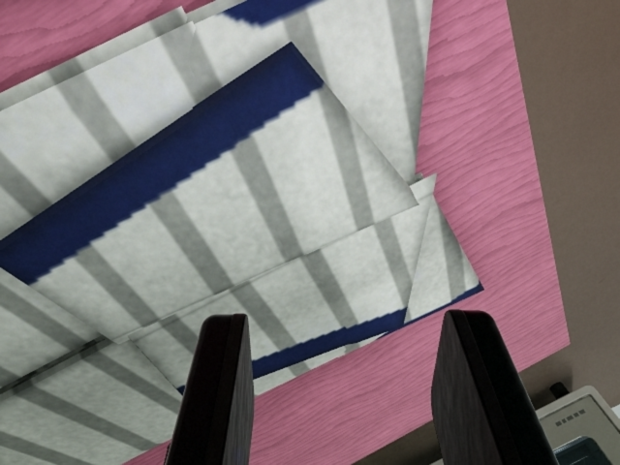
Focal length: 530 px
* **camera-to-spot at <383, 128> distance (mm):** 154
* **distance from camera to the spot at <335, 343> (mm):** 217
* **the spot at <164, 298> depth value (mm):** 167
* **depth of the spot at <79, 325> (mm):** 169
